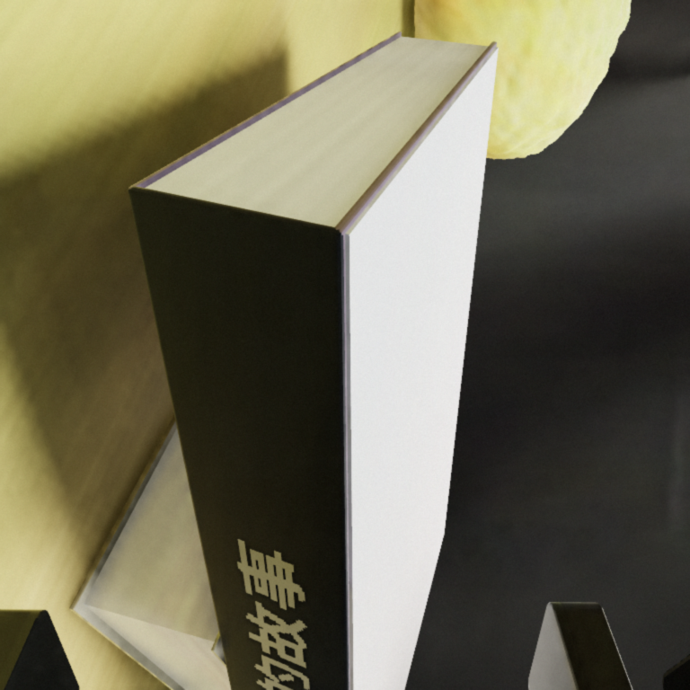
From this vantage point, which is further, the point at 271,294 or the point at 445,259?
the point at 445,259

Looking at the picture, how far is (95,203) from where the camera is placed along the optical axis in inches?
5.83

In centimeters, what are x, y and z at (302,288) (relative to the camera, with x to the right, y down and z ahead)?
(-0.6, -0.8, 9.0)

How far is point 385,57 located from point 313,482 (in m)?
0.130

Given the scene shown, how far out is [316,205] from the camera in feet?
0.303

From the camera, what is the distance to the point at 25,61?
0.122 m

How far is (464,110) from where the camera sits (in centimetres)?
16.1

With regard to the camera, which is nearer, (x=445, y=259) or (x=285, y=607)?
(x=285, y=607)

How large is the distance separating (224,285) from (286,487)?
40mm

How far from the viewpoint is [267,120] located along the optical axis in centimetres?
12.7

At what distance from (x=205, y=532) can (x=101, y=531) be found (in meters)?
0.054

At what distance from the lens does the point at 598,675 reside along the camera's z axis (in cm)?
7.8

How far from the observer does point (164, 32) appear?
0.162m

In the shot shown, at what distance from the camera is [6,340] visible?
13.0 centimetres

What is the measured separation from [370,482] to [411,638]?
0.164 metres

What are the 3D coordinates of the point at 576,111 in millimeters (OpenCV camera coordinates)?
(142, -144, 400)

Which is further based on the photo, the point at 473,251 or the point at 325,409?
the point at 473,251
